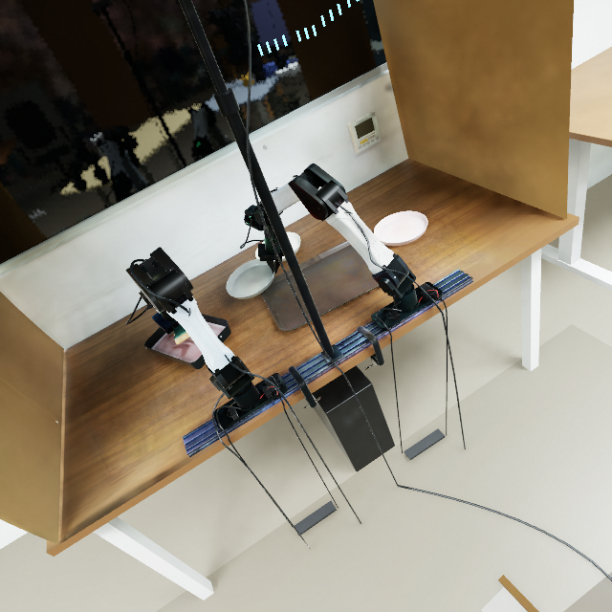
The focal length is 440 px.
Query: For this image, determine the depth of the spot at (x=390, y=186). Answer in metres. Round it. Use a full sentence.
Result: The image puts the spot at (x=390, y=186) at a depth of 1.8 meters.
Query: Could you check which is nearer to the camera, the spot at (x=458, y=282) or the pale blue grey plate located at (x=255, y=280)? Use a full sentence.
Result: Measured from the camera, the closer of the spot at (x=458, y=282) and the pale blue grey plate located at (x=255, y=280) is the spot at (x=458, y=282).
Query: Say how far the pale blue grey plate located at (x=255, y=280) is from the spot at (x=84, y=38). Answer in metres. Round it. Use a full sentence.
Result: The Euclidean distance from the pale blue grey plate located at (x=255, y=280) to the spot at (x=84, y=38) measures 0.9 meters.
Query: Is the spot at (x=360, y=81) in front of the spot at (x=84, y=38), as seen from the camera? Yes or no?
Result: no
Query: please estimate depth for the spot at (x=89, y=288)
Answer in metres. Round it. Use a full sentence.
Result: The estimated depth of the spot at (x=89, y=288) from the camera is 1.6 meters.
